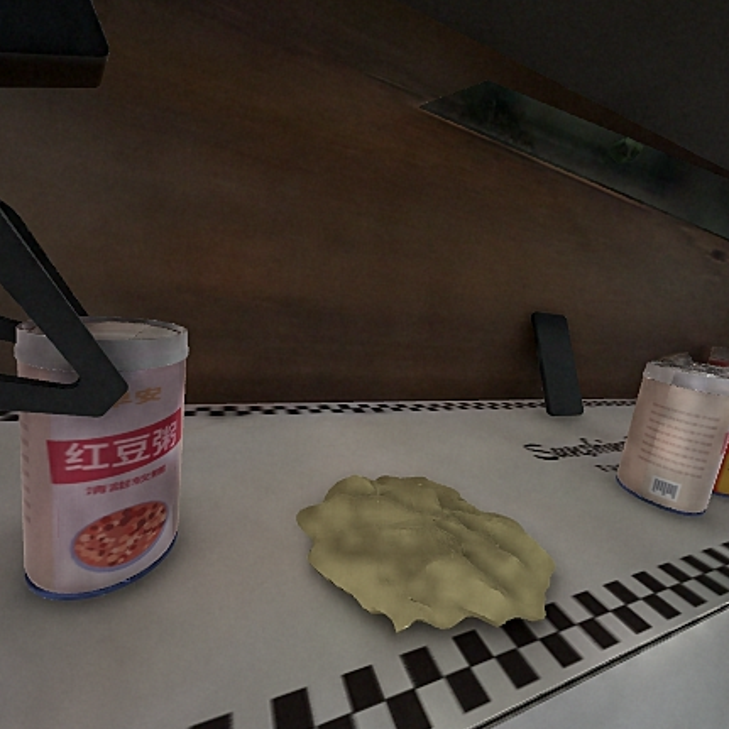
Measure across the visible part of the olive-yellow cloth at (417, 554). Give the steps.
True size ≈ 14.1 cm
Opposite edges: (308, 554), (549, 554)
Apparent size = 549 - 308 = 241 px
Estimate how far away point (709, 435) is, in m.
0.277
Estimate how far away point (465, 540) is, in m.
0.205
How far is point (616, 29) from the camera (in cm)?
37.8
